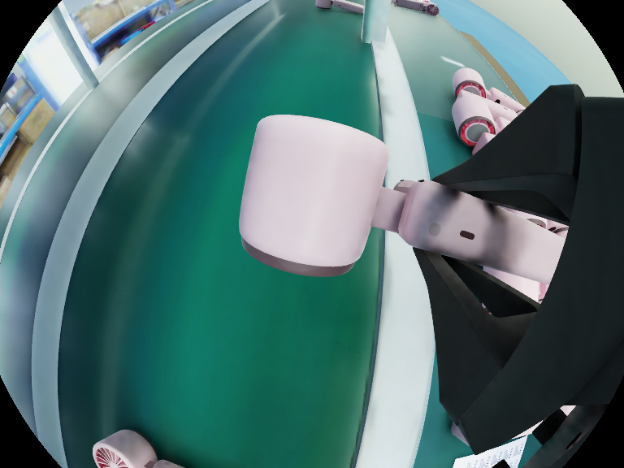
dist the pink fan at (322,182) to point (503,279)?
[1] 2.5 inches [2] 5.2 inches [3] 7.5 inches [4] 3.6 inches
[3]
depth from camera for the pink fan at (322,182)
[1] 5.8 inches [2] 3.0 inches [3] 1.5 inches
[2]
Which of these is closer to the viewer: point (318,292) or point (364,225)?
[1] point (364,225) [2] point (318,292)
[1]
How far from the camera would you say point (251,268) is?
[1] 8.9 inches [2] 6.1 inches [3] 4.2 inches
[1]
How far does the camera sit from point (405,99)?
[1] 12.2 inches [2] 6.5 inches
[1]
What's the range from the camera to point (136,369)?
[1] 4.6 inches [2] 7.1 inches
[2]
